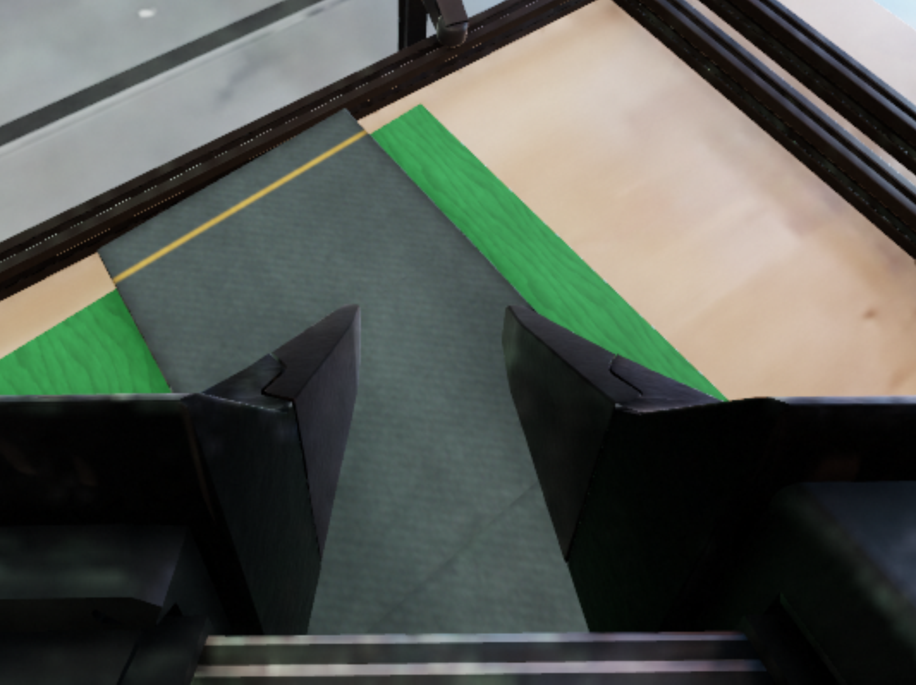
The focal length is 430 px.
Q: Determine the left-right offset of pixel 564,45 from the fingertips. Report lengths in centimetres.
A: Right 12.2 cm
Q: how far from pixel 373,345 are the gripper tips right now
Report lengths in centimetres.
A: About 4.2 cm
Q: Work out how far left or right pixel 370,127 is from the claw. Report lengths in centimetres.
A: Left 2.6 cm
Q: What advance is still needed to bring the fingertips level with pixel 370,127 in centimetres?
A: About 24.0 cm
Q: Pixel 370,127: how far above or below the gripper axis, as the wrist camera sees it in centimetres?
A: Up 2.6 cm
